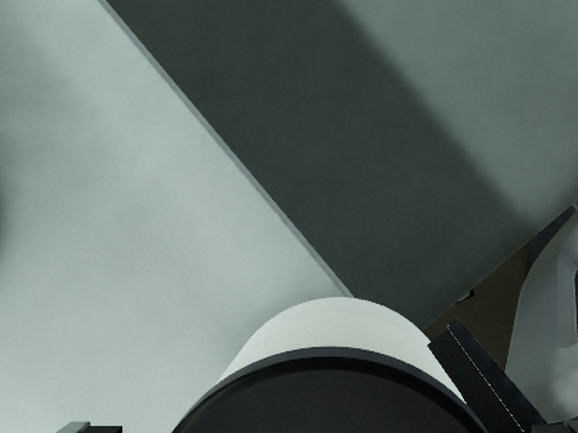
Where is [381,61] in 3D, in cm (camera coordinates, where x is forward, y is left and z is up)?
(56.4, -6.6, 11.0)

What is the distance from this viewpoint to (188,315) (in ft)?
1.04

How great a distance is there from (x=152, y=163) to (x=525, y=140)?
330 mm

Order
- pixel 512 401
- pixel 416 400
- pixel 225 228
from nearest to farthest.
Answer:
pixel 416 400
pixel 512 401
pixel 225 228

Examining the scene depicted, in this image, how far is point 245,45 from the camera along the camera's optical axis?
1.874ft

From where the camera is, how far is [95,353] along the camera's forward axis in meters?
0.32

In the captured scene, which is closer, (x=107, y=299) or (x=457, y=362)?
(x=457, y=362)

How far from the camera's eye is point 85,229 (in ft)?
1.05

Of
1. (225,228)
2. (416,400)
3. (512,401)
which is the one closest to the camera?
(416,400)

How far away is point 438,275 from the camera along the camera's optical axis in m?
0.57

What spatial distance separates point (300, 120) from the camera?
1.869ft

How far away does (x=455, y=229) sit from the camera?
0.56 m

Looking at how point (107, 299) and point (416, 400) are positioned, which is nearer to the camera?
point (416, 400)

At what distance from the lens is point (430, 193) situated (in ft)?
1.85

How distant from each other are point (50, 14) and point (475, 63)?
0.33 metres

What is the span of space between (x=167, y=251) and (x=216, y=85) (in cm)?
27.8

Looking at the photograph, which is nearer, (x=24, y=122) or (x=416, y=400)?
(x=416, y=400)

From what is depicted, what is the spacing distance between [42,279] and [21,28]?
99mm

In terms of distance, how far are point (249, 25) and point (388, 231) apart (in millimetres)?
177

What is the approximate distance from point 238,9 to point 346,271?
0.664 ft

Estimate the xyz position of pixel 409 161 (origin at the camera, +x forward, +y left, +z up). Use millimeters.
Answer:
(565, -86, 39)

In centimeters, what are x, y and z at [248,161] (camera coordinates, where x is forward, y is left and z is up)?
(57.3, 2.9, 3.9)

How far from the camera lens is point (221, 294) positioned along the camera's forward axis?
0.32 metres
